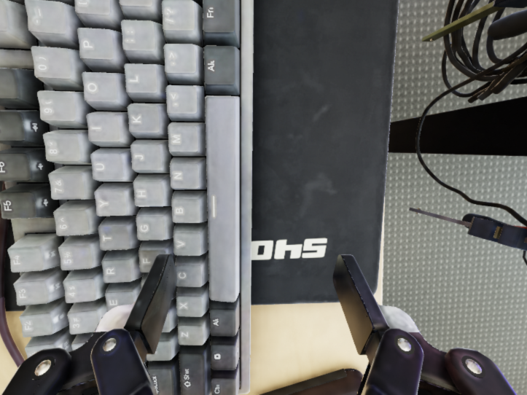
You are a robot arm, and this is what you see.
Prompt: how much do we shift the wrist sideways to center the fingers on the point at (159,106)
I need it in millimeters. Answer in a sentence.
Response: The off-center distance of the point at (159,106) from the gripper centerline is 48 millimeters to the left.

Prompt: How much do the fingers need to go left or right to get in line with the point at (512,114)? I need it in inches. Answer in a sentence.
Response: The off-center distance of the point at (512,114) from the gripper centerline is 14.5 inches to the right.

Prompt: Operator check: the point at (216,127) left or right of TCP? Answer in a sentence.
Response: The lateral correction needed for the point at (216,127) is to the left.

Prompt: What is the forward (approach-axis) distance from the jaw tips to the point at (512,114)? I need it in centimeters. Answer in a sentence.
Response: The remaining forward travel before the fingers are even with the point at (512,114) is 23.4 centimeters.

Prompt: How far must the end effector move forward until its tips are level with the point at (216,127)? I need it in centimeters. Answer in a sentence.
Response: For the fingertips to be even with the point at (216,127), the arm must advance 1.8 centimeters.

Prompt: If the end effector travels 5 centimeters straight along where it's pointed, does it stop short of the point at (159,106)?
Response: No

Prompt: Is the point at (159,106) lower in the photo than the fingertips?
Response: No.

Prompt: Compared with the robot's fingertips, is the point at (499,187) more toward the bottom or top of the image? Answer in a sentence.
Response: The point at (499,187) is nearer the top of the image than the robot's fingertips.

